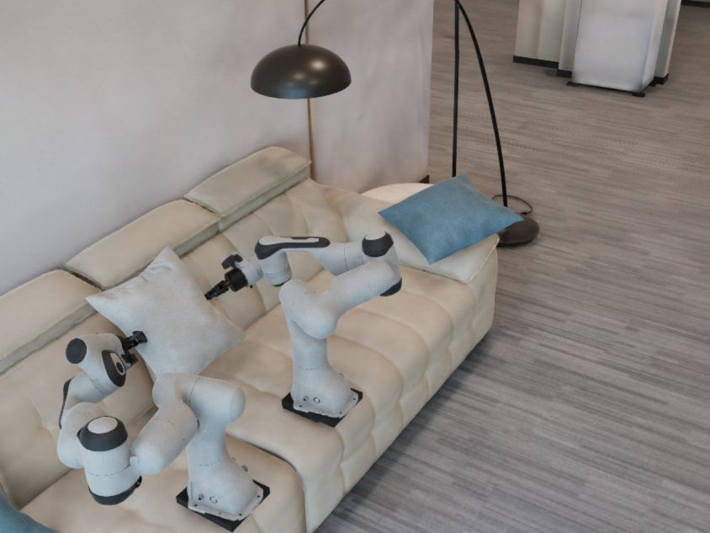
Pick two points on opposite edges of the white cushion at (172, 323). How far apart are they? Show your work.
Actual size ≈ 36.8 cm
Endpoints: (132, 278), (207, 364)
Size in the image = √((207 − 132)² + (364 − 278)²) = 114 px
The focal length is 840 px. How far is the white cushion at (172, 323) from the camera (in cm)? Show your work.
Depth = focal length × actual size / size in the image = 840 × 36.8 / 114 = 271.2 cm
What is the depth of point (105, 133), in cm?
286.1
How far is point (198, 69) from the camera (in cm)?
315.7
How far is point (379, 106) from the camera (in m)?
4.37
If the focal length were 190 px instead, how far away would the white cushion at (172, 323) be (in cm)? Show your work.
Depth = focal length × actual size / size in the image = 190 × 36.8 / 114 = 61.3 cm
